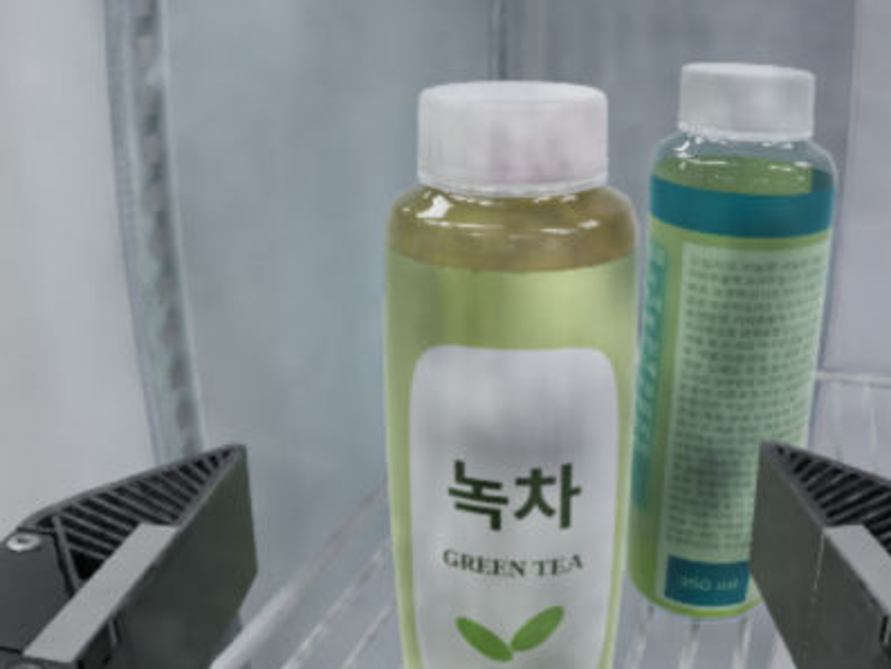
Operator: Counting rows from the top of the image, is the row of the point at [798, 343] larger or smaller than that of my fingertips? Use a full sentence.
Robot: The row number is smaller for the point at [798, 343].
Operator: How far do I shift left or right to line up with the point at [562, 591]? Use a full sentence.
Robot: Measured sideways from the fingers, the position of the point at [562, 591] is 1.3 centimetres to the right.
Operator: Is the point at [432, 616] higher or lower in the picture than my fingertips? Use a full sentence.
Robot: The point at [432, 616] is lower in the picture.
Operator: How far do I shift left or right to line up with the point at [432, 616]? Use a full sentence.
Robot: Measured sideways from the fingers, the position of the point at [432, 616] is 1.7 centimetres to the left.
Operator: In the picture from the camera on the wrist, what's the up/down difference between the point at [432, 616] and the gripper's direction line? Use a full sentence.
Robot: The up/down move of the end effector in its own frame that lines it up with the point at [432, 616] is 4.4 centimetres down.
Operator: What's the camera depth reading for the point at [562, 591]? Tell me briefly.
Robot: The depth of the point at [562, 591] is 18.3 centimetres.
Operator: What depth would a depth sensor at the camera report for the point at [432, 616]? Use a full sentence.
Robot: The point at [432, 616] has a depth from the camera of 19.1 centimetres.
